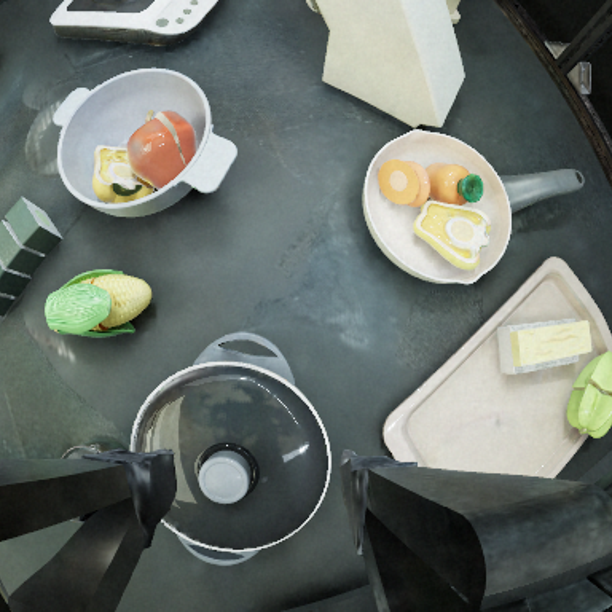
If the gripper were to line up with the toy star fruit at (600, 413), would it shift left or right?

right

What's the forward offset of the point at (27, 362) from the fingertips along the tool axis? In centimeters, please. Roughly is fine. Leave out the unit.

15

Sideways distance, fingertips to the point at (27, 362)? In centimeters, please. Roughly is fine. Leave out the unit. Use signs: + is right.

-21

